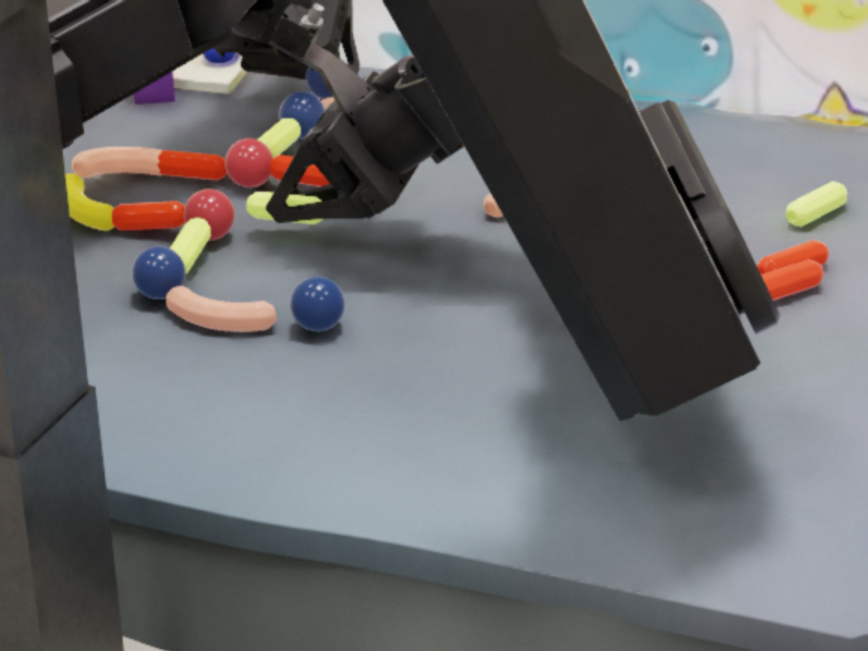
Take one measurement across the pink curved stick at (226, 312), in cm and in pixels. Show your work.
True size ≈ 7.6 cm
Endpoints: (166, 301), (275, 322)
Size in the image = √((275 - 166)² + (322 - 301)²) = 111 px
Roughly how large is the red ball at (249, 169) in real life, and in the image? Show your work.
True size ≈ 3.4 cm
Endpoints: (249, 139), (249, 187)
Size in the image = 187 - 139 = 48 px
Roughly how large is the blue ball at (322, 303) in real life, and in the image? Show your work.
True size ≈ 3.5 cm
Endpoints: (290, 303), (345, 303)
Size in the image = 345 - 290 = 55 px
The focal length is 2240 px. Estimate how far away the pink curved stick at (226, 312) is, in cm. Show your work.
Distance = focal length × true size / size in the image = 2240 × 7.6 / 111 = 153.4 cm
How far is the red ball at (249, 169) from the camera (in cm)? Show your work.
Distance = focal length × true size / size in the image = 2240 × 3.4 / 48 = 158.7 cm
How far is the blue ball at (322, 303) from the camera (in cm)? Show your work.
Distance = focal length × true size / size in the image = 2240 × 3.5 / 55 = 142.5 cm
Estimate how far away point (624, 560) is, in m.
1.223
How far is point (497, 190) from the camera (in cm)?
113.2
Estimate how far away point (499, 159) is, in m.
1.109
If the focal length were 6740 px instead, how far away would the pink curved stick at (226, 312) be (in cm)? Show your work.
Distance = focal length × true size / size in the image = 6740 × 7.6 / 111 = 461.5 cm
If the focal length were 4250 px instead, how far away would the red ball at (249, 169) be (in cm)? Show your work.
Distance = focal length × true size / size in the image = 4250 × 3.4 / 48 = 301.0 cm
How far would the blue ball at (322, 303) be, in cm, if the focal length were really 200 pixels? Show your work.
Distance = focal length × true size / size in the image = 200 × 3.5 / 55 = 12.7 cm
